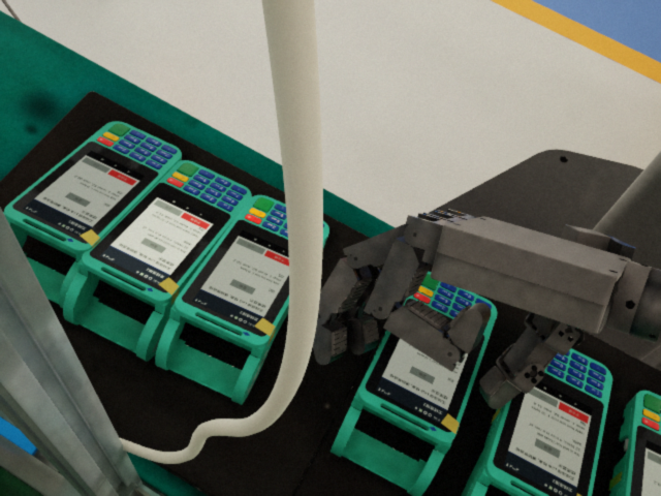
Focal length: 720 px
> I want the depth gap: how far behind the spot at (353, 384) is the spot at (365, 55)? I need it in m. Number only.
1.15
> distance from camera to the spot at (320, 238)? I need it in m. Number only.
0.12
> Can you tell if the spot at (343, 87) is closer to the camera than the spot at (136, 326)? Reply YES or NO.
NO
> How far is the spot at (145, 464) from me, looking through this camera? I need it in m. Number only.
0.54
> Could you tell me how far apart the spot at (136, 326) and the spot at (19, 228) really are? I need it in m. Number only.
0.12
> Quick one: depth of the spot at (19, 228)? I need it in m. Number only.
0.58
